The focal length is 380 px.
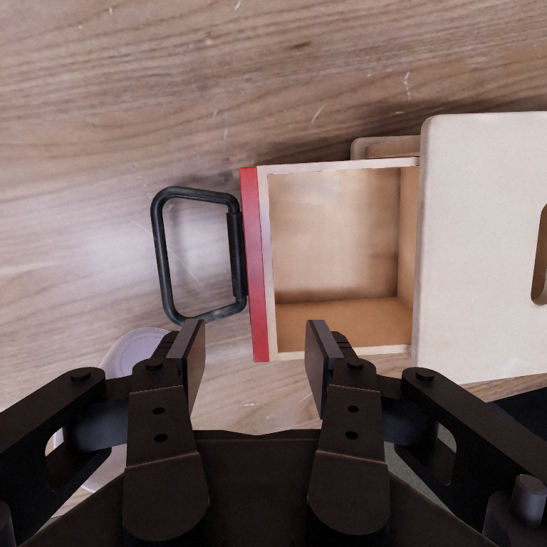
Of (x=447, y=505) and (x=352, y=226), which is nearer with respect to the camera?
(x=447, y=505)

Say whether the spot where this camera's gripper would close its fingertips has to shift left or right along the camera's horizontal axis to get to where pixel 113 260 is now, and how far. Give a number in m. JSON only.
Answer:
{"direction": "left", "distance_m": 0.113}

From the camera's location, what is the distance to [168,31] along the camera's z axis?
25.4cm

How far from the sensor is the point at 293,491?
6.8 cm

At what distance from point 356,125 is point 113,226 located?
19.6 centimetres

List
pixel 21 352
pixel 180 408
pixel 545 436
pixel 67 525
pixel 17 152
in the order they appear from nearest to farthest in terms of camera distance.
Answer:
pixel 67 525, pixel 180 408, pixel 17 152, pixel 21 352, pixel 545 436

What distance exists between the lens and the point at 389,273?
30.5 centimetres

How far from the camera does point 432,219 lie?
0.641 ft

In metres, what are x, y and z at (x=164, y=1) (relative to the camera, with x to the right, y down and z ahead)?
(-0.071, -0.179, 0.250)

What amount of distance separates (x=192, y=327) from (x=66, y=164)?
0.194m

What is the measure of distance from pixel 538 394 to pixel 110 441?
81.0 centimetres

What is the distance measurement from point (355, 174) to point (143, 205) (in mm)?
159

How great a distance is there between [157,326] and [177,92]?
0.174m

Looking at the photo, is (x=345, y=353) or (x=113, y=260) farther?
(x=113, y=260)

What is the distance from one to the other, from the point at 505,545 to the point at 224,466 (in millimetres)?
53

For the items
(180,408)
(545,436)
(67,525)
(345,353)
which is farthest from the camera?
(545,436)

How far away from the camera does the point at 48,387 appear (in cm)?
9.7

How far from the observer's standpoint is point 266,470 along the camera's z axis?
0.072 metres

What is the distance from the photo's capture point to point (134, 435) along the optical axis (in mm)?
72

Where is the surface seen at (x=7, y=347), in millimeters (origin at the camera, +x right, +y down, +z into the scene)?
(-202, 56, 289)

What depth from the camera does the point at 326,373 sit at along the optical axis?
0.120m

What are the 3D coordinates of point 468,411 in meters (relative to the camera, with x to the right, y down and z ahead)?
(0.047, 0.033, 0.091)

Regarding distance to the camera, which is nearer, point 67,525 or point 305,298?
point 67,525

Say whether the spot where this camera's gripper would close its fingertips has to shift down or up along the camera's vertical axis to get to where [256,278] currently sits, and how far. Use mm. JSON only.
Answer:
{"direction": "up", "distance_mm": 26}

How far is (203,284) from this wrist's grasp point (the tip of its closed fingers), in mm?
157

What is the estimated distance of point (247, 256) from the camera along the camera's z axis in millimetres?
210

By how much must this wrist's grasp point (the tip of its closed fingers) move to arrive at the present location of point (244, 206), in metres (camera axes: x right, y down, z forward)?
(-0.008, -0.065, 0.052)
